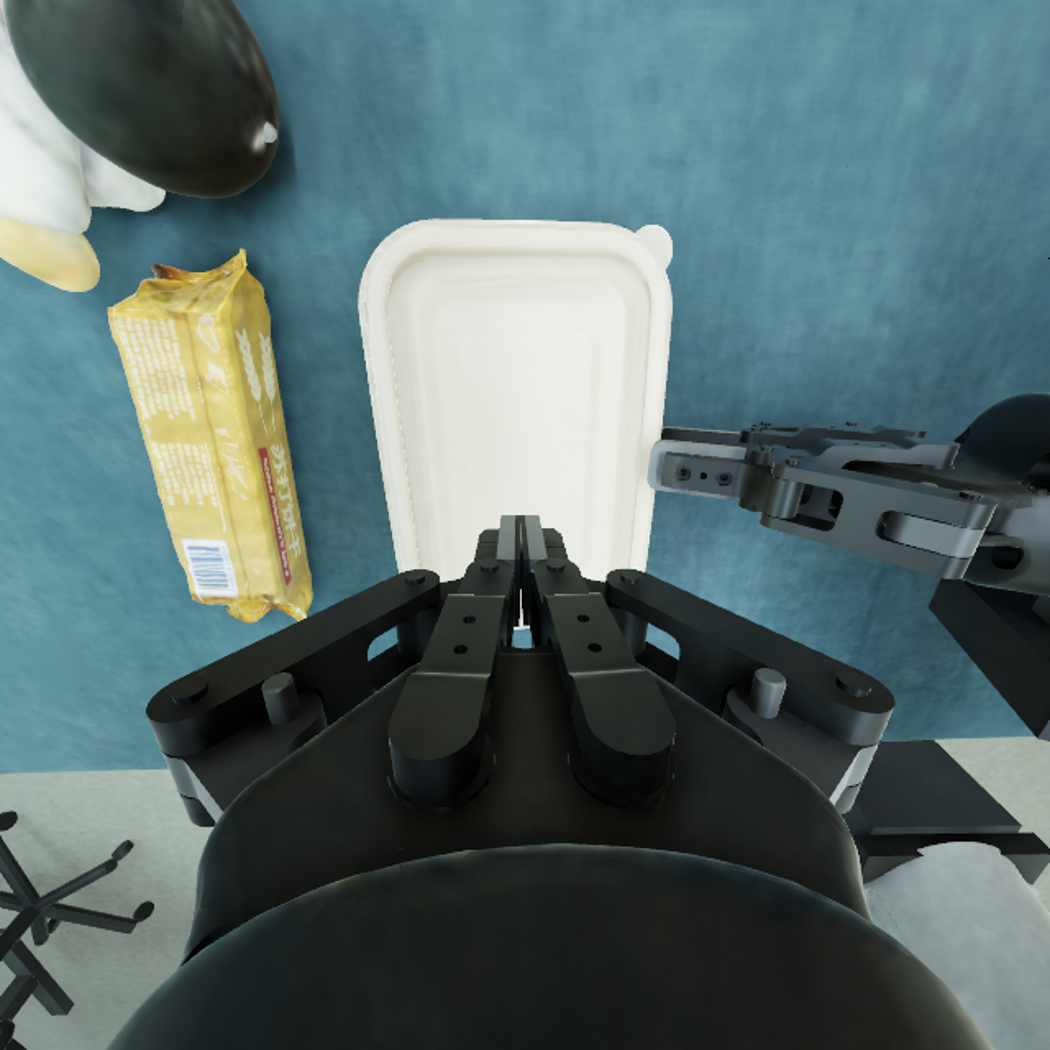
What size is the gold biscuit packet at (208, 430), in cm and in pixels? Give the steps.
True span ≈ 19.3 cm
Opposite edges: (181, 271), (240, 620)
Apparent span = √((240 - 181)² + (620 - 271)²) = 354 px
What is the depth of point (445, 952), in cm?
2.4
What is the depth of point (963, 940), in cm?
35.9
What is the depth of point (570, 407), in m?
0.195
